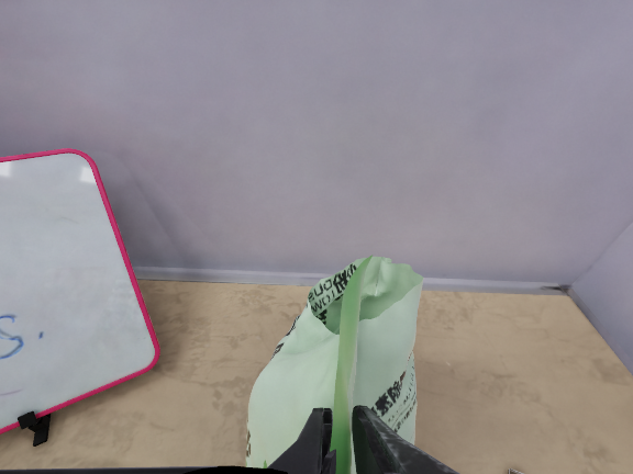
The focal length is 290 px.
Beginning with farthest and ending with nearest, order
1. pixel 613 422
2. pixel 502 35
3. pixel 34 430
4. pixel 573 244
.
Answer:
pixel 573 244 → pixel 613 422 → pixel 34 430 → pixel 502 35

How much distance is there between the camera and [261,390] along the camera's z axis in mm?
179

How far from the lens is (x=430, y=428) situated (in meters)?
0.377

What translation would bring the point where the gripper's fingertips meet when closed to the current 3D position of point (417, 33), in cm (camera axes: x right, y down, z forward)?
(10.4, -28.8, 21.6)

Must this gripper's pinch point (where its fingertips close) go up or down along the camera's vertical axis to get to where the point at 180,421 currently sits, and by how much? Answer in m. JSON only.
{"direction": "down", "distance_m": 0.173}

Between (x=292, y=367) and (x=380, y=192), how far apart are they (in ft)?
1.155

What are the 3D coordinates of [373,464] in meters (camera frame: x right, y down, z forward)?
(0.014, 0.054, 0.070)

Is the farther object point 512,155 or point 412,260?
point 412,260

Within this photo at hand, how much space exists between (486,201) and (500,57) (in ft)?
0.687

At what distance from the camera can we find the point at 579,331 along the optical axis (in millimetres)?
497

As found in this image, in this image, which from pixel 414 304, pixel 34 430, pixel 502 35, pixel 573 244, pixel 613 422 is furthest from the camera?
pixel 573 244

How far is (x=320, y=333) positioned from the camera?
0.645 feet

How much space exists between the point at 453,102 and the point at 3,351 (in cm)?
60.9

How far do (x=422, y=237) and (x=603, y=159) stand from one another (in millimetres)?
276

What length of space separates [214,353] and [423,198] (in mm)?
402

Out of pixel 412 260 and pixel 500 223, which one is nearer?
pixel 500 223

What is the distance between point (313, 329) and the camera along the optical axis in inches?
7.78

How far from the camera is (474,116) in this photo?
38.2 centimetres

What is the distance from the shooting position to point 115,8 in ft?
1.047

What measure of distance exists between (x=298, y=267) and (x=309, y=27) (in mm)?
386

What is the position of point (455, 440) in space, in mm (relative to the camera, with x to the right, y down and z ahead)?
(178, 259, 368)

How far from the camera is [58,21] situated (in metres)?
0.328

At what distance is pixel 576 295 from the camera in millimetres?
583

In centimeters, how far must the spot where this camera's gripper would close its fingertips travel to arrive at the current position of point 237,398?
34.6

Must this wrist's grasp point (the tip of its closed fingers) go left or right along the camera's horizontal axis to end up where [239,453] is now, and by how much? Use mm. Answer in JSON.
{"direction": "left", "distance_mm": 100}

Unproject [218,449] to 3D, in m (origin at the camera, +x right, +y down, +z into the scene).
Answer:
(-0.116, 0.254, 0.353)

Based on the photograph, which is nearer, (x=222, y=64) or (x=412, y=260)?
(x=222, y=64)
